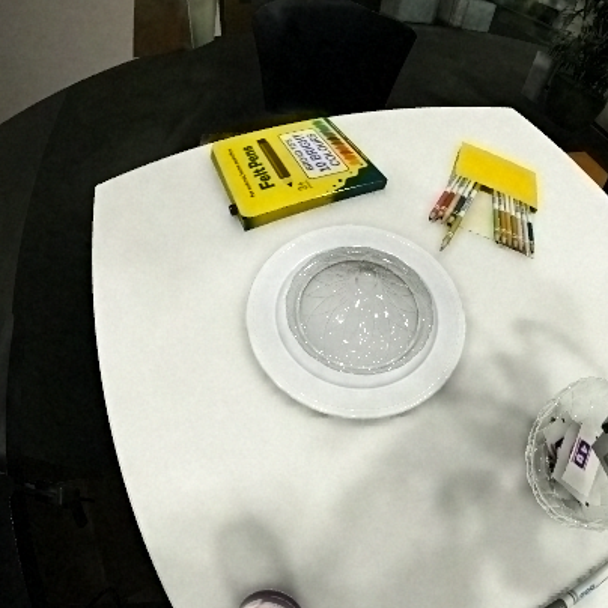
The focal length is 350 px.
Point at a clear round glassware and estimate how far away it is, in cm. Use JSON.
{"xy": [369, 324], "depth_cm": 26.6}
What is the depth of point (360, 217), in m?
0.359
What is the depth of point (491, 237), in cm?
36.7
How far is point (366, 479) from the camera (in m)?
0.243
